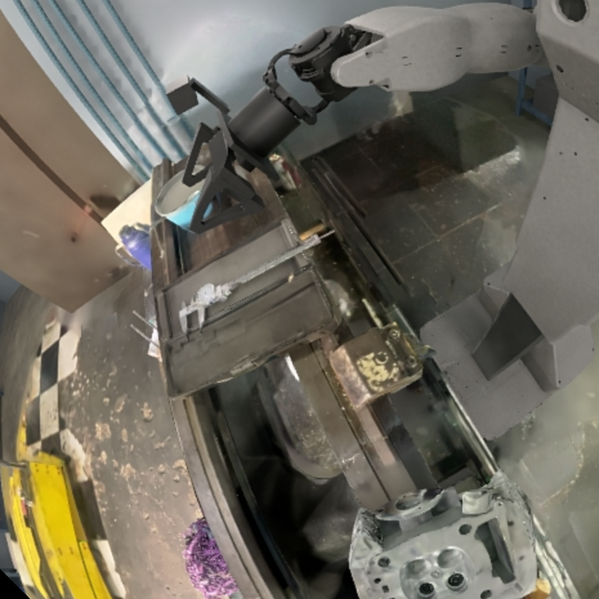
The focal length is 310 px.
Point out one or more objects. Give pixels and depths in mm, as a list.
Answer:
- worn metal stop block [362, 366]: 371 mm
- flat grey tray [253, 334]: 468 mm
- light grey engine casing [478, 546]: 184 mm

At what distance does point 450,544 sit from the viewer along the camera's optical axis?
19.6 cm

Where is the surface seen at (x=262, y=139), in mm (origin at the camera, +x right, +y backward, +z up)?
(-40, -269, 154)

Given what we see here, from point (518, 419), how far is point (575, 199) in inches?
34.75

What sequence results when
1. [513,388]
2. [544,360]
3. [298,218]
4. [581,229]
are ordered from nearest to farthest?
1. [581,229]
2. [544,360]
3. [513,388]
4. [298,218]

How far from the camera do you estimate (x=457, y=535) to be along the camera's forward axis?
0.197 meters

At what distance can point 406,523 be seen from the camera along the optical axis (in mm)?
244

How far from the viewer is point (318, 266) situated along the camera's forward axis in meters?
1.064

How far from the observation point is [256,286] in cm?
50.2

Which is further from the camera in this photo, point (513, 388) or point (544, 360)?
point (513, 388)

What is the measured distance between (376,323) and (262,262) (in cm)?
50.5

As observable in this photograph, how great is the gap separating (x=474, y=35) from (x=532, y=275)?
36.2cm

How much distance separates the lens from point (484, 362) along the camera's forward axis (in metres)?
0.841

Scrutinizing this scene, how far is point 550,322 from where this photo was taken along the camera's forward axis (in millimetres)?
385

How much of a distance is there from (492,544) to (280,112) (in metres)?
0.513

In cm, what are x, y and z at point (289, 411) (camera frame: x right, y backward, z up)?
(-3.6, -88.7, -33.8)

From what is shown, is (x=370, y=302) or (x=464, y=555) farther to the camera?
(x=370, y=302)

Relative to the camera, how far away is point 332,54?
210mm
